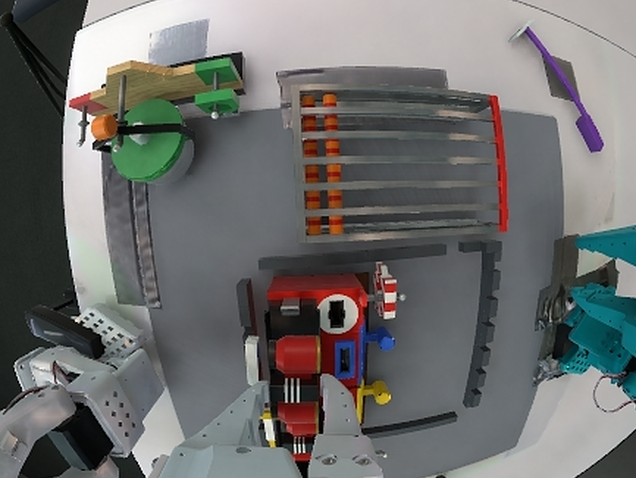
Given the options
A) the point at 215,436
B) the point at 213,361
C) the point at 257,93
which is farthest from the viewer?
the point at 213,361

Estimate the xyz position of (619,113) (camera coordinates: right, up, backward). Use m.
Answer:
(0.401, 0.154, -0.220)

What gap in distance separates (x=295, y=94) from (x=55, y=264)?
1.375m

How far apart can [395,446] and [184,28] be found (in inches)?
17.66

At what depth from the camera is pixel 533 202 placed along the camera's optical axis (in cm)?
22.5

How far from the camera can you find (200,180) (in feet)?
0.691

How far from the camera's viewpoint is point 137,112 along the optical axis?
0.543ft

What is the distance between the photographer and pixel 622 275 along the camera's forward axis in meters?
0.247

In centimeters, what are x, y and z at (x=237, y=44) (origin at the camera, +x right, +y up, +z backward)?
(-6.4, 15.7, -19.9)

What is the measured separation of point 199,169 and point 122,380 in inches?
6.39

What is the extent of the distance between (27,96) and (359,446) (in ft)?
5.762

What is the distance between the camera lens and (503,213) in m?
0.166

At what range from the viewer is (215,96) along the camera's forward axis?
0.507ft

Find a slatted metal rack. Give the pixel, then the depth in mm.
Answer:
(313,99), 166 mm

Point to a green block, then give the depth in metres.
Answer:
(206,102), 0.155 metres

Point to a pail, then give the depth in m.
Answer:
(103, 130), 0.116 m

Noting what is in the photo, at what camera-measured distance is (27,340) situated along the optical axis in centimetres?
96.3

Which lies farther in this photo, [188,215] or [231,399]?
[231,399]

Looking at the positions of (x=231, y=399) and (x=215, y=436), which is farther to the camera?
(x=231, y=399)

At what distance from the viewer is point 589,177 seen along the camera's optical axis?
8.95 inches

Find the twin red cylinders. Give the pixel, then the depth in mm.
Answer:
[298,394], 136 mm
